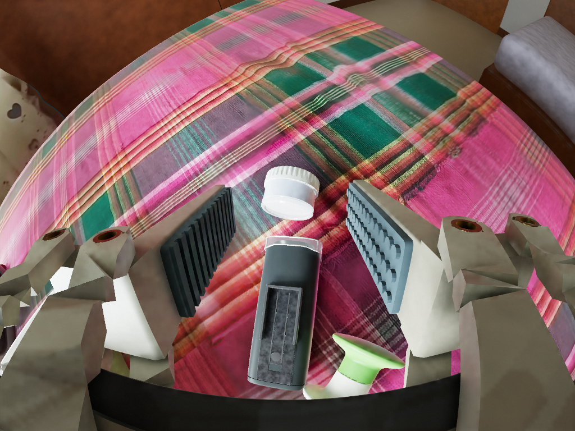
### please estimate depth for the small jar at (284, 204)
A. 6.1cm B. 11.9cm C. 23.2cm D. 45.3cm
B

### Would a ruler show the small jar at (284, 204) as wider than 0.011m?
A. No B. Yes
B

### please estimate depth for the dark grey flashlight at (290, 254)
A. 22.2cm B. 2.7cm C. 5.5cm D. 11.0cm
D

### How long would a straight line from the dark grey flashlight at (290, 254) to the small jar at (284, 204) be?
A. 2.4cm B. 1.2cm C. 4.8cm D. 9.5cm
A

